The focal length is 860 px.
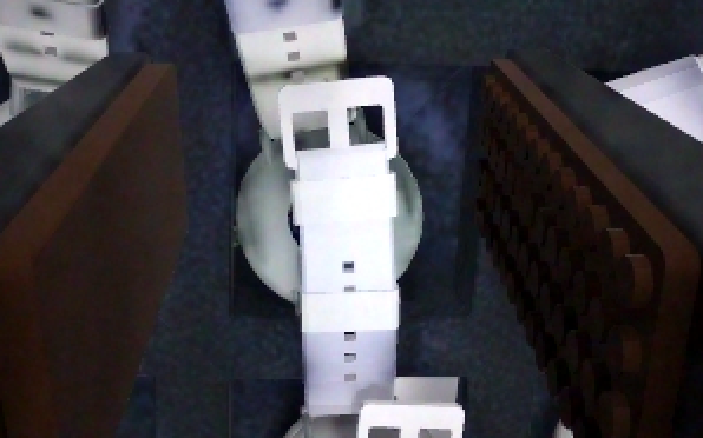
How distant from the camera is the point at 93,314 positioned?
59mm

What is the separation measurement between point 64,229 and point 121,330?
1.6cm

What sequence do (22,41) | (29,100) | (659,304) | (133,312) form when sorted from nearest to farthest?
(659,304)
(133,312)
(22,41)
(29,100)

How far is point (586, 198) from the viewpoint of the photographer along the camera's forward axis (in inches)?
2.40

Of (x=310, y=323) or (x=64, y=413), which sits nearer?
(x=64, y=413)

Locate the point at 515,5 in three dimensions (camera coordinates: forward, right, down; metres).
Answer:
(0.191, 0.036, -0.047)

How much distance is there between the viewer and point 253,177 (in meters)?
0.205

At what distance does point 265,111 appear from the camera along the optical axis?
0.194 meters

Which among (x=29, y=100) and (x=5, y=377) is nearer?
(x=5, y=377)

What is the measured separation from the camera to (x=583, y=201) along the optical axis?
0.061 meters

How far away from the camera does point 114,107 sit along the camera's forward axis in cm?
7.7

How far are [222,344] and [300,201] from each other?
4.2 cm

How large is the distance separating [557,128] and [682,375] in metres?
0.026

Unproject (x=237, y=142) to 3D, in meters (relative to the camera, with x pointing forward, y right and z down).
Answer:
(0.214, -0.028, -0.019)

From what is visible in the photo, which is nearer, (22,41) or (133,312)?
(133,312)

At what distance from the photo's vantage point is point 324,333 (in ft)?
0.654

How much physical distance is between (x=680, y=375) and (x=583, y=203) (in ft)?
0.048

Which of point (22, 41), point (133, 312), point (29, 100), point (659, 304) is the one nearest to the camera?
point (659, 304)

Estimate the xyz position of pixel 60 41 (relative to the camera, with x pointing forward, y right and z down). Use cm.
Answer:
(17.3, -5.8, -3.6)

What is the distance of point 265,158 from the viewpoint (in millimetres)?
204

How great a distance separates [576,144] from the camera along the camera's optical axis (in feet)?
0.218

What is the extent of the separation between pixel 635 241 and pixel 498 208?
0.035m

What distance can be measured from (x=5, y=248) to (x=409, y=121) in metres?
0.174
